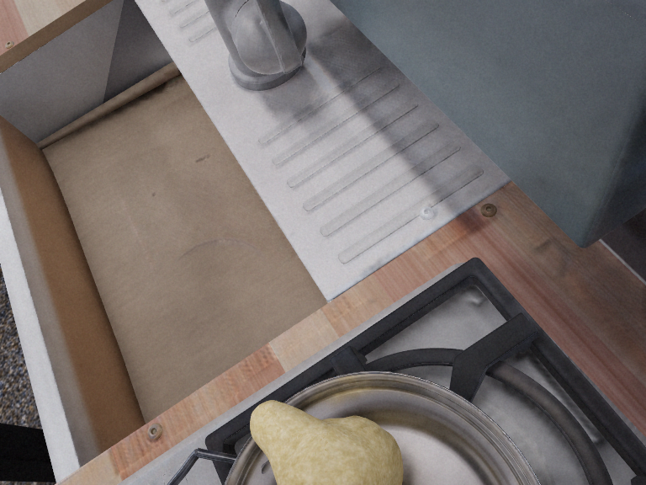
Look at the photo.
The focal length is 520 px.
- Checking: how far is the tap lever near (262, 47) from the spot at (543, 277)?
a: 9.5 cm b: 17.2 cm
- b: 17.2 cm
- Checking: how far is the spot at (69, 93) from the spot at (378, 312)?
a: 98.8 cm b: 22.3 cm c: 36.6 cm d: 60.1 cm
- c: 36.6 cm
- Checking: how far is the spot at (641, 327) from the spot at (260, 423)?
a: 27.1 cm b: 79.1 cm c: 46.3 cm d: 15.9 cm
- d: 15.9 cm
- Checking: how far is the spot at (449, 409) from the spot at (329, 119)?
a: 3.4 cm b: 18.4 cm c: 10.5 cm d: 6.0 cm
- b: 18.4 cm
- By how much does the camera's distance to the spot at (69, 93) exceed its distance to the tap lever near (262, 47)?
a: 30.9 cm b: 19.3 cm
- b: 19.3 cm
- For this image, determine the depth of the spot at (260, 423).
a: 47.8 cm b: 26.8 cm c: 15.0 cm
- c: 15.0 cm
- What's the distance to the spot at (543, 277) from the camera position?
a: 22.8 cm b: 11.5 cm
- a: 22.8 cm
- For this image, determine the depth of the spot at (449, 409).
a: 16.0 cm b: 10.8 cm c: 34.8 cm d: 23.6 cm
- a: 16.0 cm
